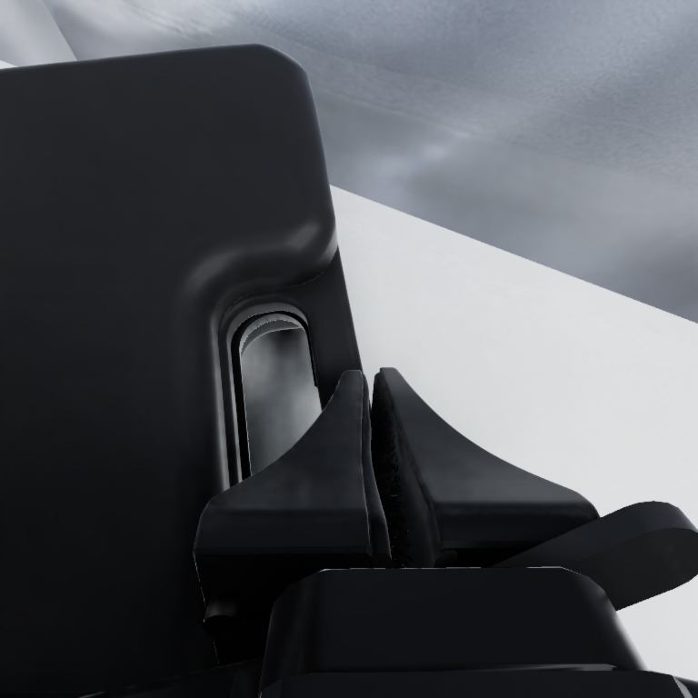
How far from pixel (96, 500) is pixel (204, 84) in millimetres? Say it as you would aloud.
One hundred twenty-three millimetres.
With pixel (249, 473) as zero, what's the depth of pixel (464, 346) in millimetres? Say it as you would aloud.
Forty-four millimetres.
From the camera's point of view, is pixel (96, 500) or pixel (369, 471) farther away?
Pixel (96, 500).
distance from pixel (369, 471) to pixel (683, 347) in millimetres? Say it as you would aloud.
One hundred sixty-three millimetres.
what depth is pixel (54, 77) at
Measure in millimetres. Say it as you would aloud.
One hundred forty-one millimetres.
